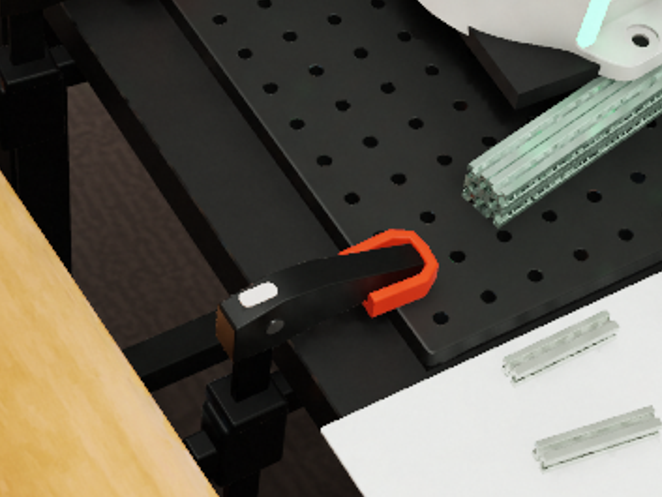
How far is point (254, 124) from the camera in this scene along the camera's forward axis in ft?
3.181

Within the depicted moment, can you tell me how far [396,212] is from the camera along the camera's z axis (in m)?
0.935

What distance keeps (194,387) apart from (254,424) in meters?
0.866

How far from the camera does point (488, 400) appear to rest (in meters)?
0.888

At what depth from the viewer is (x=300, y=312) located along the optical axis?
874 millimetres

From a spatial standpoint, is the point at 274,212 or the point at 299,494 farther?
the point at 299,494

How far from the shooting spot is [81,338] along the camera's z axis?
90.3cm

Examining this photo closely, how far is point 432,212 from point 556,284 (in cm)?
6.6

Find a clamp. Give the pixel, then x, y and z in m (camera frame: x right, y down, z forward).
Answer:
[225,445], at (-0.047, 0.087, 0.921)

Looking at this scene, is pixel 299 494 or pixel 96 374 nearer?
pixel 96 374

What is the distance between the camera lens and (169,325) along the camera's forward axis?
1813mm

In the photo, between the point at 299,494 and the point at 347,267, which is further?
the point at 299,494

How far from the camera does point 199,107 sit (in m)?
0.980

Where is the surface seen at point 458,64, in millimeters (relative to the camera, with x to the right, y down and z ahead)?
(62, -89, 993)

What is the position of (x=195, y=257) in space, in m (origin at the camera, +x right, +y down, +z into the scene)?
(-0.122, 0.008, 1.860)

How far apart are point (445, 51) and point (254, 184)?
0.121m

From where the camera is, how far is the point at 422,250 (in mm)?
904

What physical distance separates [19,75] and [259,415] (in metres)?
0.228
